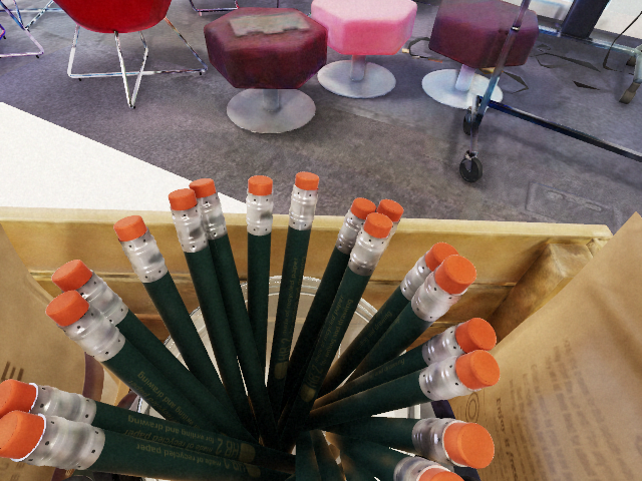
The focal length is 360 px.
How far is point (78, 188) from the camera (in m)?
0.39
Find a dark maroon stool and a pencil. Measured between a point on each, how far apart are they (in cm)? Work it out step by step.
Dark maroon stool: pixel (266, 40), depth ≈ 146.1 cm
Pencil: pixel (425, 386), depth ≈ 8.1 cm
Offset across the image ≈ 87.0 cm
Depth offset = 146.1 − 8.1 = 138.0 cm
Total distance = √(offset across the image² + depth offset²) = √(87.0² + 138.0²) = 163.1 cm
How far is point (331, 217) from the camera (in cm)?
18.3
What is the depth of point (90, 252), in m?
0.20
